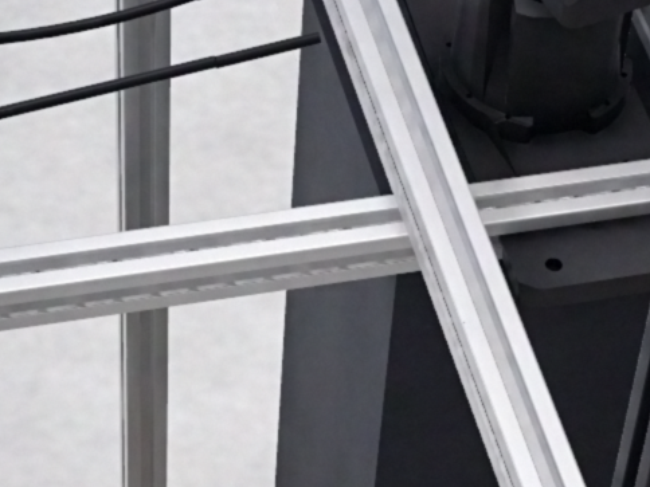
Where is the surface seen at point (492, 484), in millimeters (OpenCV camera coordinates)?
(65, 94, 1033)

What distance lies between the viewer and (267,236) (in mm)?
905

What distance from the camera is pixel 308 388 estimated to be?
112.0 cm

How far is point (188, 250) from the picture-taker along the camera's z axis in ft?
2.949

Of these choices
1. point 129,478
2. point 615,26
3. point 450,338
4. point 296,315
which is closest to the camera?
point 450,338

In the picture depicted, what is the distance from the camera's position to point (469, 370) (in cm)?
85.6

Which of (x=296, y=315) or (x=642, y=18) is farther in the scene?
(x=296, y=315)

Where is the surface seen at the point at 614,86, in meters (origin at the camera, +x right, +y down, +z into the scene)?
(0.104, -0.056, 0.956)

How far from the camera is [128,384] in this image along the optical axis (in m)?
1.241

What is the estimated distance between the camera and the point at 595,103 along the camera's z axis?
0.949 metres

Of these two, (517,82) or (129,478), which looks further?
(129,478)

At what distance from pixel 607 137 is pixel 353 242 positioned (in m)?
0.113

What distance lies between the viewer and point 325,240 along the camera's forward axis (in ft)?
2.947

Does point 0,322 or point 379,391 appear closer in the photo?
point 0,322

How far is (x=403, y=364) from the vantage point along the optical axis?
96.4 cm

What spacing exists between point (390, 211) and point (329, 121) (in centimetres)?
9.6

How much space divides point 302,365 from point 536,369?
0.294m

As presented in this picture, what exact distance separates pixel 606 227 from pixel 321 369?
198 millimetres

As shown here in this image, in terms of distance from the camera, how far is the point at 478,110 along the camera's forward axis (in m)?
0.947

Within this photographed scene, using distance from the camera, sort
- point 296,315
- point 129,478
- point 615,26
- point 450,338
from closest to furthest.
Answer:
point 450,338 → point 615,26 → point 296,315 → point 129,478

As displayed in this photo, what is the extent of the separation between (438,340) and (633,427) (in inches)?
10.91

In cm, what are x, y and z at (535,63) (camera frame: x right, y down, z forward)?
(7.3, -6.2, 92.6)

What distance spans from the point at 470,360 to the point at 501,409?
2.4 cm
